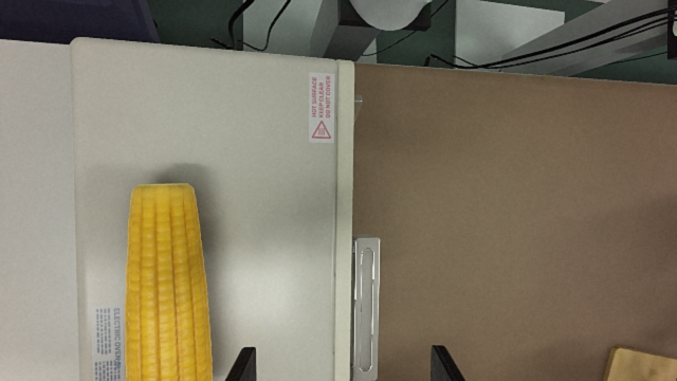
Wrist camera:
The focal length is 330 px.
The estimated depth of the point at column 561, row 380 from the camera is 0.568 m.
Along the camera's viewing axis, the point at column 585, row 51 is 0.972 m out.
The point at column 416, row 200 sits 0.493 m from the camera.
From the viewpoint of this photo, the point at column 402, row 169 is 0.486 m away.
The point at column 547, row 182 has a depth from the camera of 0.540 m.
